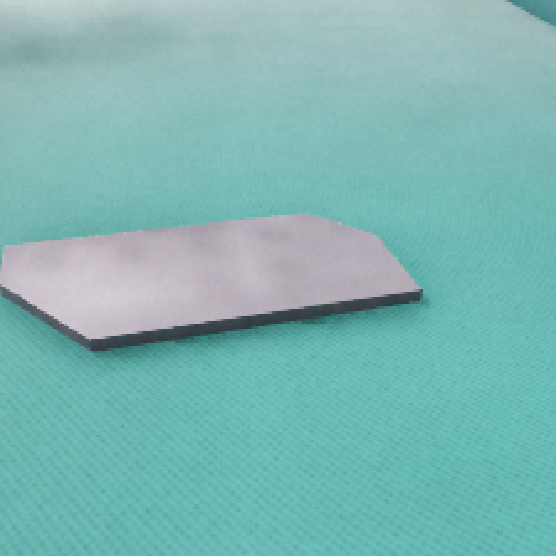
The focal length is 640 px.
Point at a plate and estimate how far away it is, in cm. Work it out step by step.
Pixel: (250, 287)
Edge pixels: (12, 302), (397, 261)
Size in the image = √((397 − 12)² + (302 − 261)²) = 387 px
Real size ≈ 9.6 cm
Distance = focal length × real size / size in the image = 640 × 9.6 / 387 = 15.9 cm
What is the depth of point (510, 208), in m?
0.210
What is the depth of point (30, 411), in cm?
12.6
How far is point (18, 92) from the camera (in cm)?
29.3
